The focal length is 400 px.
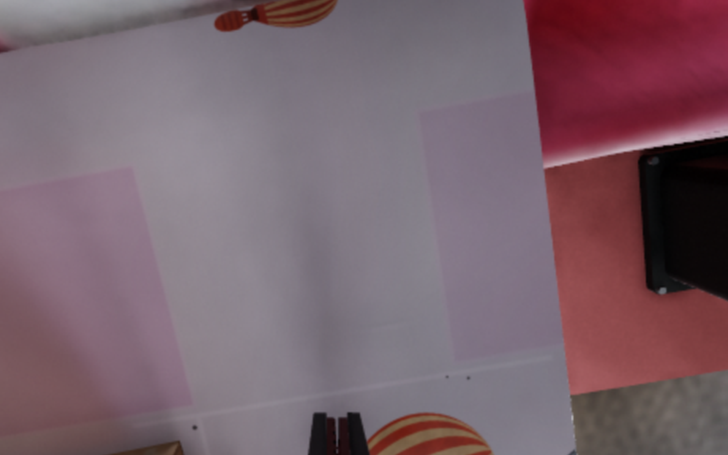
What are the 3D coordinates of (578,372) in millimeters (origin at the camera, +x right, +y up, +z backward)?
(300, -201, -631)

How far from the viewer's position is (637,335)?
0.626 metres

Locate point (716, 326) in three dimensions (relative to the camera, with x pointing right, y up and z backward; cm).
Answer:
(48.6, -13.2, -63.4)

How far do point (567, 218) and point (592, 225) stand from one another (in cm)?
3.6

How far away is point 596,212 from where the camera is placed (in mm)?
576

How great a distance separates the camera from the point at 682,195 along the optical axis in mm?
533

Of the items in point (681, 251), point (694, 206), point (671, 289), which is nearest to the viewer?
point (694, 206)

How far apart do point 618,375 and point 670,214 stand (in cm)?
24.3

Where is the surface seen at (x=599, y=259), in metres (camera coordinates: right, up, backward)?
(0.315, -0.039, -0.593)

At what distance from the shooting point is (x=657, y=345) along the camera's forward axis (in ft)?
2.074

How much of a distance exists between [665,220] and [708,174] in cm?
8.6

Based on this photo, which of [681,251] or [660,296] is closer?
[681,251]

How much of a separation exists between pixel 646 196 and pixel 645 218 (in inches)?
1.24

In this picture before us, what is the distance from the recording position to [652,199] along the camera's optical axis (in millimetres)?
567

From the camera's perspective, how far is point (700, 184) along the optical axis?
19.93 inches

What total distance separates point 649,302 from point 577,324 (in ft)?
0.338

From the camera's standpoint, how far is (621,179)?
56.9 cm

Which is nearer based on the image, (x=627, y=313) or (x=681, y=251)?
(x=681, y=251)

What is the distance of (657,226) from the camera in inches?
22.69

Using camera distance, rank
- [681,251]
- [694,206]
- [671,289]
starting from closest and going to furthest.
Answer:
1. [694,206]
2. [681,251]
3. [671,289]

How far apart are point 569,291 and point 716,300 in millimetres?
205

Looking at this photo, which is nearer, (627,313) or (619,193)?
(619,193)

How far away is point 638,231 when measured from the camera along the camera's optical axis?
1.931ft
